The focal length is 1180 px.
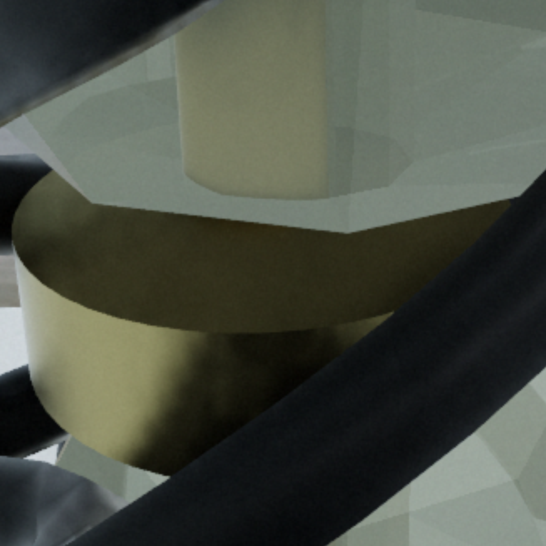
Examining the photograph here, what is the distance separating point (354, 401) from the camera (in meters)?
0.042

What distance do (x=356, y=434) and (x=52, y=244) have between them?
0.90 inches

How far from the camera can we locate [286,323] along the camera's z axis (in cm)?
5.2

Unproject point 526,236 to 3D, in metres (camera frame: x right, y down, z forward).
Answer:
(0.009, -0.001, 0.044)

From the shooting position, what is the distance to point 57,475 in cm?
6.3

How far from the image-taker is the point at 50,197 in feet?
0.208

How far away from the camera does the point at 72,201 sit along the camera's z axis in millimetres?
63

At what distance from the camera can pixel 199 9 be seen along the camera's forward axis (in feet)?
0.114

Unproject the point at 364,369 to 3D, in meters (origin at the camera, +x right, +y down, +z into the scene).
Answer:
(0.003, 0.003, 0.043)

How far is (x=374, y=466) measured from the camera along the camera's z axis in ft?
0.139

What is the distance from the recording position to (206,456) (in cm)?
4.4

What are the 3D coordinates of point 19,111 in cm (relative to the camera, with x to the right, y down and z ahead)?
(-1.0, -0.6, 4.5)

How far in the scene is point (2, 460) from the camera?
67 millimetres
